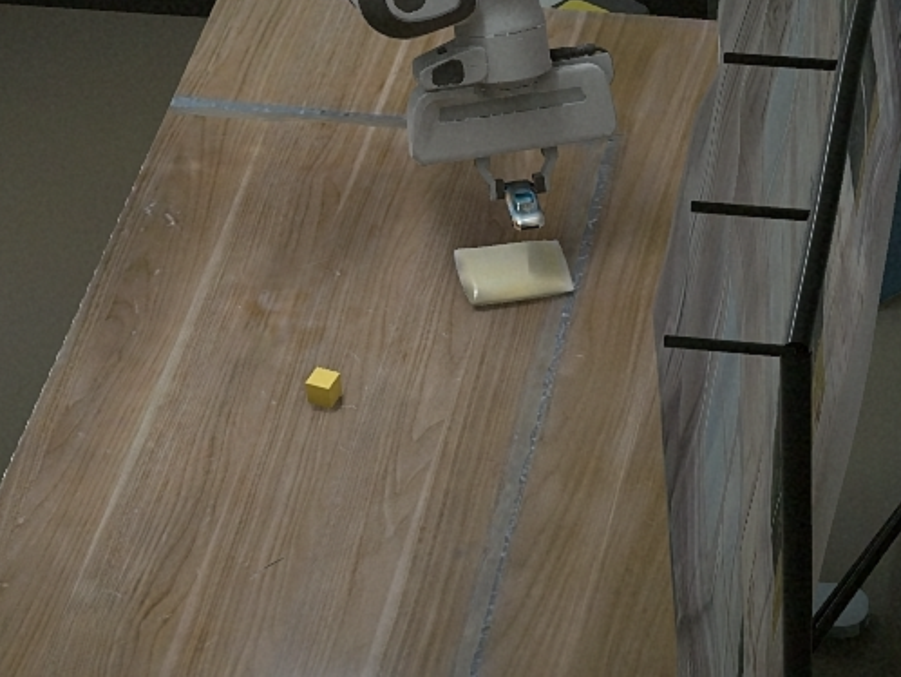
Operator: From end to end, how long is the pale yellow sponge at <507, 265>? Write numbers in words.
Robot: eleven centimetres
Operator: How far does the toy car at <527, 198> lie from the point of view of this shot? Write numbers in words.
Robot: three hundred seventy-one centimetres
Operator: Guess how far the pale yellow sponge at <507, 265> is from the lens. Write numbers in words.
Robot: three hundred seventy-three centimetres
